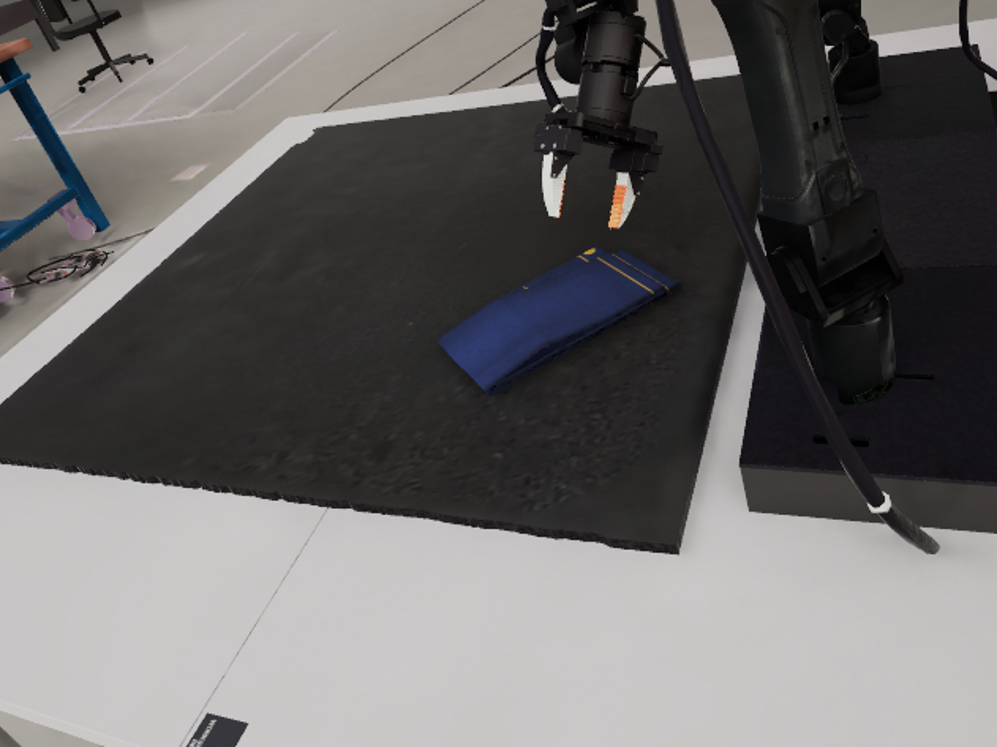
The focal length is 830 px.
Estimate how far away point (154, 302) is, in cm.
134.1
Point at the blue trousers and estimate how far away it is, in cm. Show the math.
Location: (511, 346)
Edge pixels: (460, 366), (643, 262)
Size in pixels = √((643 − 460)² + (366 − 262)²) = 210 px
Real size ≈ 25.6 cm
Depth = focal length × real size / size in pixels = 830 × 25.6 / 210 = 101.2 cm
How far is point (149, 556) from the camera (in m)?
0.863
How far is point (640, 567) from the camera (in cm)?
67.9
